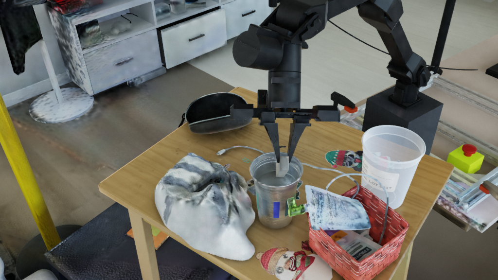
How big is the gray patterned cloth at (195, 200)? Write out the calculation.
Physical size: about 19.8 cm
Opposite edges: (159, 181), (248, 227)
Size in the image = sqrt((248 - 159)^2 + (227 - 181)^2) = 100 px
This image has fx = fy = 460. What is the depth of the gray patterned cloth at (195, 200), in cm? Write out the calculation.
Distance = focal length * physical size / size in the image = 460 * 19.8 / 100 = 91.1 cm
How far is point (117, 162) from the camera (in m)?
2.512
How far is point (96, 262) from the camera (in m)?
1.476
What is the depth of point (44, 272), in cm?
145.8
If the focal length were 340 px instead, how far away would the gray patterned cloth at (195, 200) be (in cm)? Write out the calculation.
Distance = focal length * physical size / size in the image = 340 * 19.8 / 100 = 67.3 cm
